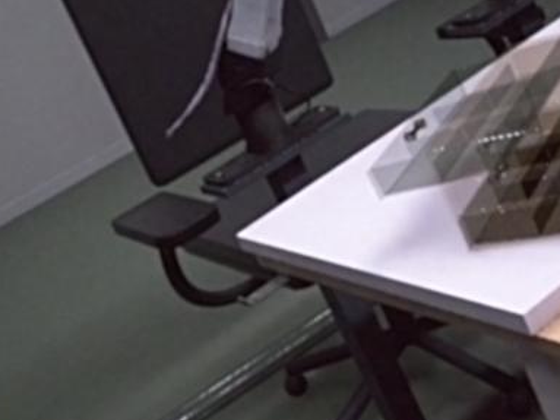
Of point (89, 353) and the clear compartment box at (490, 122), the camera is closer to the clear compartment box at (490, 122).
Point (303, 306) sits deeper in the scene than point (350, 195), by 1.31 m.
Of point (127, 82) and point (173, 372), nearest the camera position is point (127, 82).
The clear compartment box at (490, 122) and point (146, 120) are 1.16 m apart.
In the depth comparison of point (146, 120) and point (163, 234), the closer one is point (163, 234).
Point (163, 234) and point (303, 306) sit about 1.01 m from each other.
